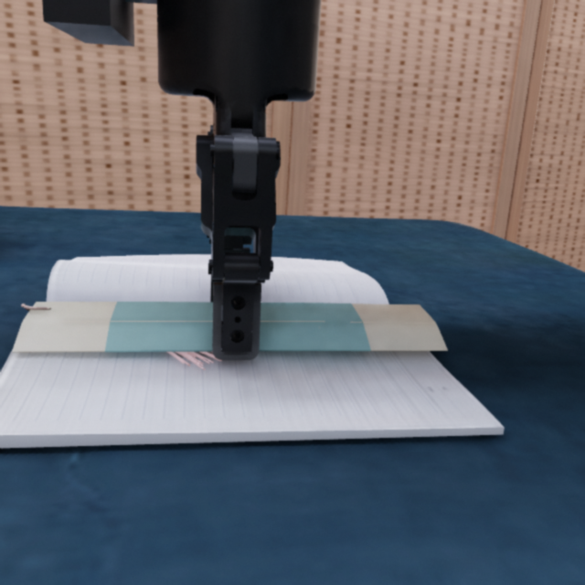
The distance from the camera to the green cream strip at (134, 324) is 308 mm.
From where the picture was taken, pixel (546, 570) is about 182 mm away.
From the camera's viewpoint, the closer of pixel (536, 429) and pixel (485, 100) is pixel (536, 429).
Pixel (435, 370) is at a depth of 310 mm.
